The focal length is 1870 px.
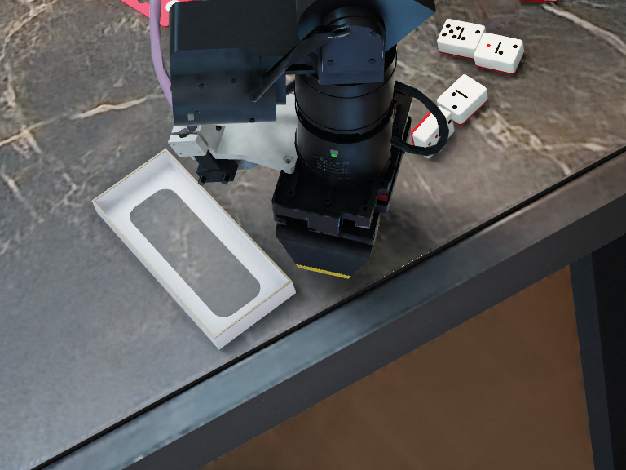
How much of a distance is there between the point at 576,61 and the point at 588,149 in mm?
75

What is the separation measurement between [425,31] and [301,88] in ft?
0.919

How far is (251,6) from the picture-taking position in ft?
3.398

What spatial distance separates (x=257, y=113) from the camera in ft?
3.443

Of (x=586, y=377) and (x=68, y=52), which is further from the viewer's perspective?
(x=586, y=377)

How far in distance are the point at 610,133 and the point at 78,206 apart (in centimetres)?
36.4

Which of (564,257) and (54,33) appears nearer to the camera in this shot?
(564,257)

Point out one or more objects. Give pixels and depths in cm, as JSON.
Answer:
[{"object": "white domino tile", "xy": [499, 52], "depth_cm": 127.8}, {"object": "shallow white box", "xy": [209, 242], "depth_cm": 124.9}]

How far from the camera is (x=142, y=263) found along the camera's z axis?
1.249m

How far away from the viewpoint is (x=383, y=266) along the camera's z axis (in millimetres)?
1214

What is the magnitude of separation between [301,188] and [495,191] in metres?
0.167

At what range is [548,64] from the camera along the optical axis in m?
1.282

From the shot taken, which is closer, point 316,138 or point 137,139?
point 316,138

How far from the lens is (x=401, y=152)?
114.7 centimetres

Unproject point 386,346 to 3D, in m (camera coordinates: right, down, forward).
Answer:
(0.048, 0.072, 1.207)

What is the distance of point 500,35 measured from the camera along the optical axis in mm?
1304

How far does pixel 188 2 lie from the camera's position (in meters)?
1.038

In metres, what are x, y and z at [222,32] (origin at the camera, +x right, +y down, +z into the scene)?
(-0.050, -0.111, 1.025)
